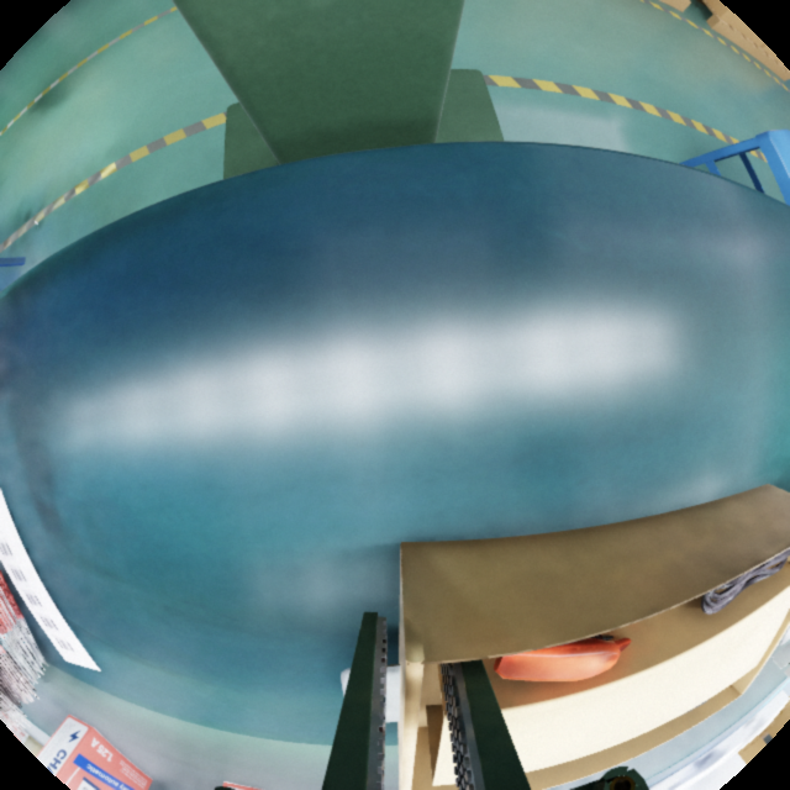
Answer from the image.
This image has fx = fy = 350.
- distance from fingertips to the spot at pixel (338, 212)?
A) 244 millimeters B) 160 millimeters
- B)
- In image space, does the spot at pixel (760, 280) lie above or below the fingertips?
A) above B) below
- A)
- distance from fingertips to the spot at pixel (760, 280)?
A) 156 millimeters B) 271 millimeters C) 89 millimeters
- B)
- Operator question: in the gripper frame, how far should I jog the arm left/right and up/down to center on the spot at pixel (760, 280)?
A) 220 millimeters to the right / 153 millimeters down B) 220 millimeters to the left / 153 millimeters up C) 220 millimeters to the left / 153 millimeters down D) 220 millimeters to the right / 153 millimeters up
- D)
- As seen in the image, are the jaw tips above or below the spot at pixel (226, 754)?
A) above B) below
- A)
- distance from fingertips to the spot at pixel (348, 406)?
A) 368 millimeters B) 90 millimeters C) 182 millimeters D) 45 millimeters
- B)
